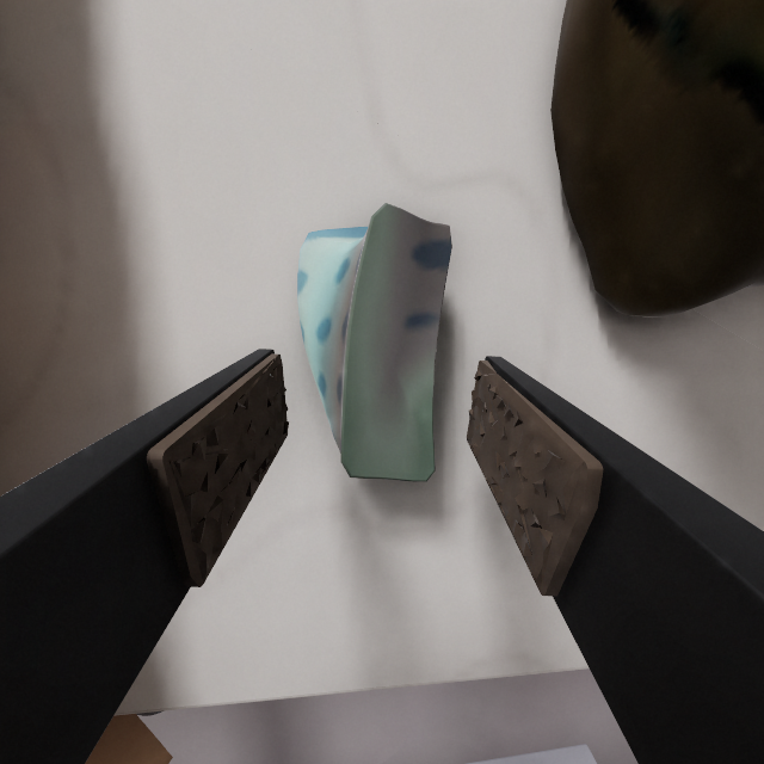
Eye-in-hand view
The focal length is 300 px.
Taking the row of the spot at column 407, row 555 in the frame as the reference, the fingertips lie above it.
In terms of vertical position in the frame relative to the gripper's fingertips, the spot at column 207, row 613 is further down.
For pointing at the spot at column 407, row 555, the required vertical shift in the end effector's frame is down.
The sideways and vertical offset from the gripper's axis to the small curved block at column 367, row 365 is 0.4 centimeters to the left and 0.6 centimeters up.
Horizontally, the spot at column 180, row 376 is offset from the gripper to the left.
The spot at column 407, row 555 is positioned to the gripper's right.
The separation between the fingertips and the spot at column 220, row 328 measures 7.9 centimeters.
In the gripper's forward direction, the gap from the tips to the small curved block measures 1.0 centimeters.
